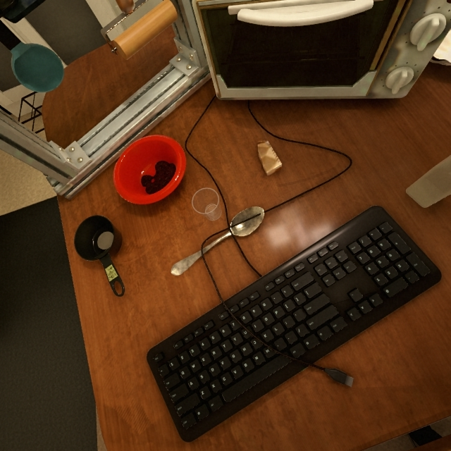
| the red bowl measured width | 0.148 metres |
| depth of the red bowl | 0.487 metres |
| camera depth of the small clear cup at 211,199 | 0.430 metres |
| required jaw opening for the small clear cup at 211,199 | 0.046 metres |
